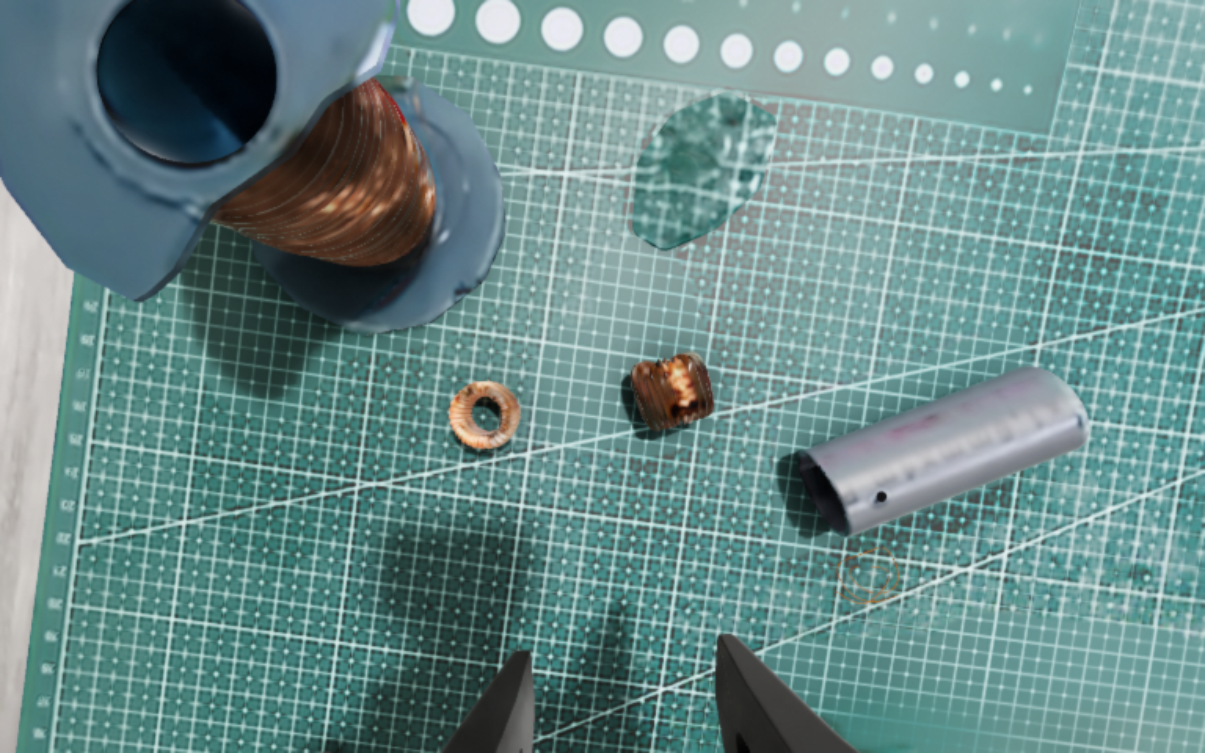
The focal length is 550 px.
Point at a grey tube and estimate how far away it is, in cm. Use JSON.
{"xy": [904, 455], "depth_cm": 14.1}
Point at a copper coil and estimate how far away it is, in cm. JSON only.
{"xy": [499, 396], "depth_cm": 15.0}
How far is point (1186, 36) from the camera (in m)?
0.16
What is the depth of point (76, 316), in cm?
16.3
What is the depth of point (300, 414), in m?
0.17
